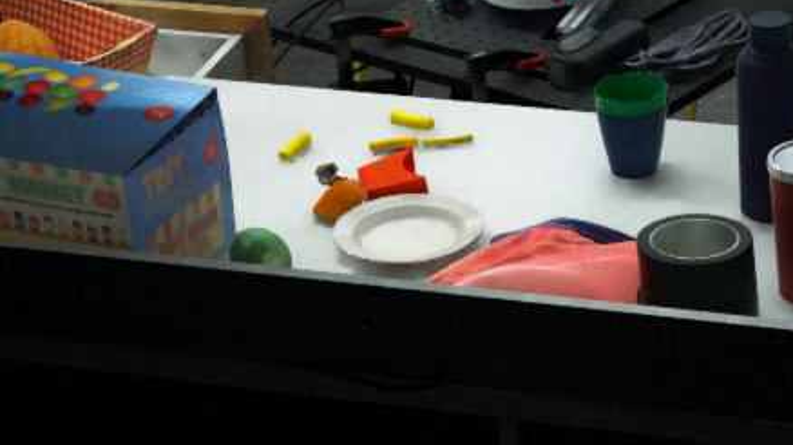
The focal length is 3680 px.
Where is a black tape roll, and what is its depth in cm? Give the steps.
Location: (681, 261)
Endpoints: (639, 265), (754, 255)
Size in the image = √((754 − 639)² + (265 − 255)²) = 115 px
True size ≈ 11.2 cm
Depth = focal length × true size ÷ size in the image = 3680 × 11.2 ÷ 115 = 358.4 cm
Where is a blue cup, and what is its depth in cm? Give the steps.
Location: (638, 147)
Endpoints: (603, 140), (662, 137)
Size in the image = √((662 − 603)² + (140 − 137)²) = 59 px
True size ≈ 6.3 cm
Depth = focal length × true size ÷ size in the image = 3680 × 6.3 ÷ 59 = 392.9 cm
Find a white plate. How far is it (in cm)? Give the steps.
Location: (417, 217)
Endpoints: (333, 228), (483, 228)
Size in the image = 483 − 333 = 150 px
True size ≈ 15.8 cm
Depth = focal length × true size ÷ size in the image = 3680 × 15.8 ÷ 150 = 387.6 cm
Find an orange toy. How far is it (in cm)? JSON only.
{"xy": [337, 196], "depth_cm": 388.6}
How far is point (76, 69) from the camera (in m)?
3.85
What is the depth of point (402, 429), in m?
3.62
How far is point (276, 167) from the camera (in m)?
4.03
